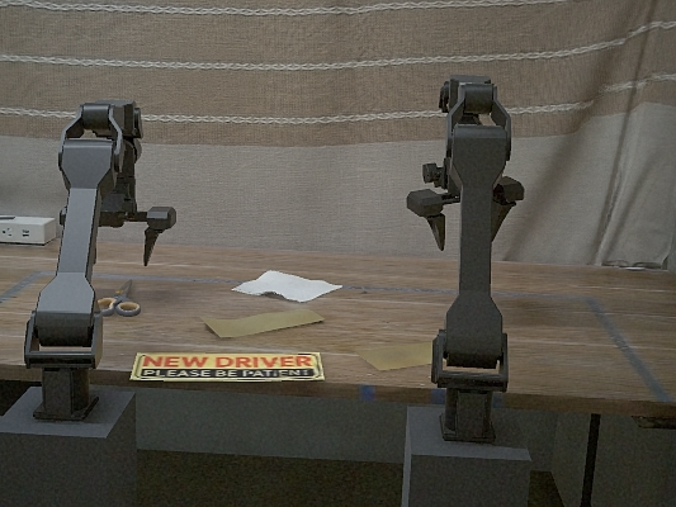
Order the yellow new driver sticker seen at (156, 366) and point (563, 299) by distance to the camera: which is closest?
(A) point (563, 299)
(B) the yellow new driver sticker seen at (156, 366)
B
How far off is the gold rectangular sheet seen at (245, 323) from whoever took this picture?
(A) 4.52 m
(B) 0.88 m
(C) 2.62 m
(D) 1.51 m
D
Would you say point (104, 327) or the white tissue seen at (282, 282) is farther from the camera?
(A) point (104, 327)
(B) the white tissue seen at (282, 282)
B
How far does the grey scissors seen at (118, 299) lie from the point of view of this shot?
(A) 1.58 m
(B) 0.79 m
(C) 2.23 m
(D) 1.12 m
A
Depth reading at point (119, 154)?
(A) 0.84 m
(B) 1.30 m
(C) 0.54 m
(D) 2.03 m
B
depth from camera for point (321, 12)
(A) 2.92 m
(B) 1.87 m
(C) 0.77 m
(D) 1.20 m
B
